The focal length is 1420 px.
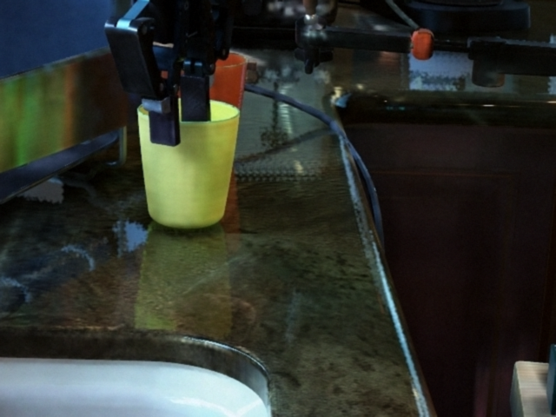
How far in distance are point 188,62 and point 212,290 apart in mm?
181

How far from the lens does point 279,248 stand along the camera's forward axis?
40.28 inches

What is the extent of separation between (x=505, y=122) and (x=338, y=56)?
0.840ft

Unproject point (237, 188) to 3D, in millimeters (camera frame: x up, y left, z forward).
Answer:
(17, 33, 1165)

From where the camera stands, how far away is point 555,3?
2184mm

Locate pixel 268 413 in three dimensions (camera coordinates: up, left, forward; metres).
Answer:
(-0.115, 0.006, 0.798)

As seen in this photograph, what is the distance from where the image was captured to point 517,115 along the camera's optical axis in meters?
1.55

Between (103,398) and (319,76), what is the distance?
0.80 m

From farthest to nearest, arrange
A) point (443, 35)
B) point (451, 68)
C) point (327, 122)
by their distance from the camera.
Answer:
point (443, 35) → point (451, 68) → point (327, 122)

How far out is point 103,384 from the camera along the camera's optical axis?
2.833 feet

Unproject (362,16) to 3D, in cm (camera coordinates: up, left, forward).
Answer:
(26.8, -11.9, 199.3)

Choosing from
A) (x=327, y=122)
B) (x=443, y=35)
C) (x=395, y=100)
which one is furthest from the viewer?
(x=443, y=35)

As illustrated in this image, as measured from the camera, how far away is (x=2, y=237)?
102.1 centimetres

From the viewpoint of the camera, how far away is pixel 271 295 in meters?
0.93

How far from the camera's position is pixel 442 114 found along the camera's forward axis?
5.072ft

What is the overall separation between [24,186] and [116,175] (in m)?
0.15

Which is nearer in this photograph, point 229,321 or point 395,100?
point 229,321

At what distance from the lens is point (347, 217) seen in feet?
3.61

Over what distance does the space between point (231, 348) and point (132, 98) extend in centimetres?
34.2

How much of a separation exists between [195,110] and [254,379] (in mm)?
267

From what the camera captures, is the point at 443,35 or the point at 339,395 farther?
the point at 443,35

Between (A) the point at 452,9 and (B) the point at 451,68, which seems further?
(A) the point at 452,9

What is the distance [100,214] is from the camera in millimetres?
1083
